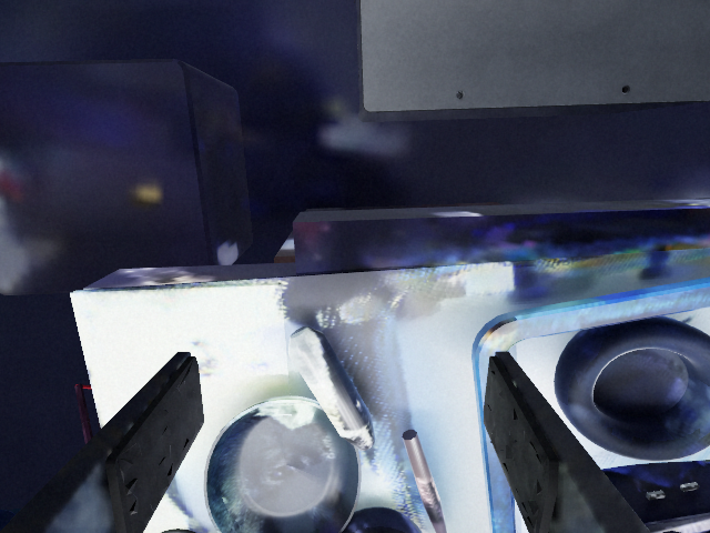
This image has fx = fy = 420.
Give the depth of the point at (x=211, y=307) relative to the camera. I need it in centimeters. It's 25.4 cm away.
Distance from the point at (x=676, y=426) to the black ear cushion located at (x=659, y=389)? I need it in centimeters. Best guess: 2.2 cm.
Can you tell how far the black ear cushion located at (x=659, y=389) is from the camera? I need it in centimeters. The depth is 25.1 cm.
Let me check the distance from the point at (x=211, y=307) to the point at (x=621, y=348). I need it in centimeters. 23.0 cm or so.
